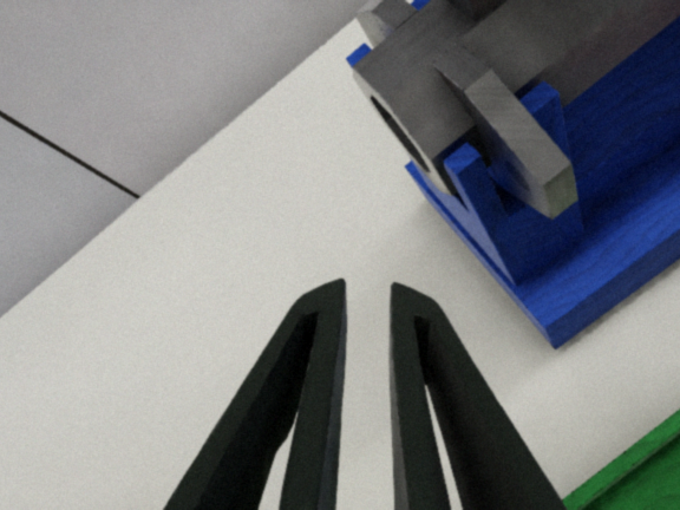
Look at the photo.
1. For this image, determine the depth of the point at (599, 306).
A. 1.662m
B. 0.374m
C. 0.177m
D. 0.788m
C
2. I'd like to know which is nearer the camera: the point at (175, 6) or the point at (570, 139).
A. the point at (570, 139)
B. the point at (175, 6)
A
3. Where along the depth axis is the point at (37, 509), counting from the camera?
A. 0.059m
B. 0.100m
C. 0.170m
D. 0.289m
D
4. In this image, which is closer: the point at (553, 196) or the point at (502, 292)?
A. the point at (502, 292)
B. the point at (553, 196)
B
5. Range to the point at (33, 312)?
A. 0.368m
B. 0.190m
A
